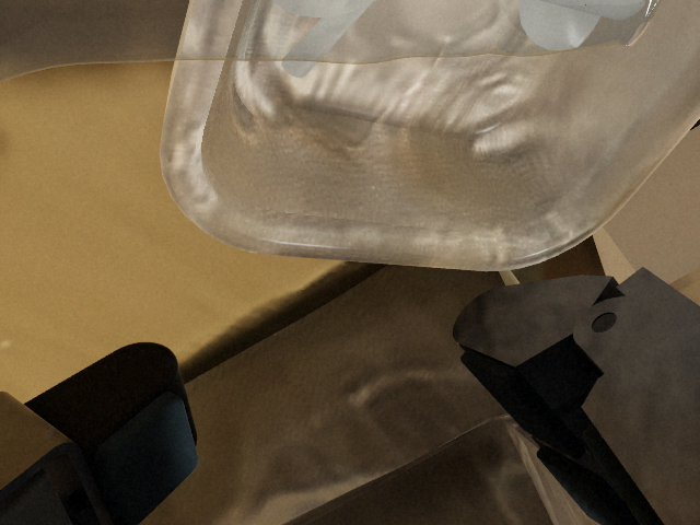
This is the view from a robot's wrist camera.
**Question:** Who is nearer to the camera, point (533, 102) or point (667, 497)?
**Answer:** point (667, 497)

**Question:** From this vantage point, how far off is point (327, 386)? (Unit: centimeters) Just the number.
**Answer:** 26.4

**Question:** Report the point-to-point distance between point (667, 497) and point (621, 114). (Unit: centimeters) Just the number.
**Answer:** 15.6

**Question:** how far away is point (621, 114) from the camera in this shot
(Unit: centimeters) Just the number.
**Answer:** 20.2

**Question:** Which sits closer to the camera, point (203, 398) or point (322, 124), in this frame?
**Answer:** point (322, 124)

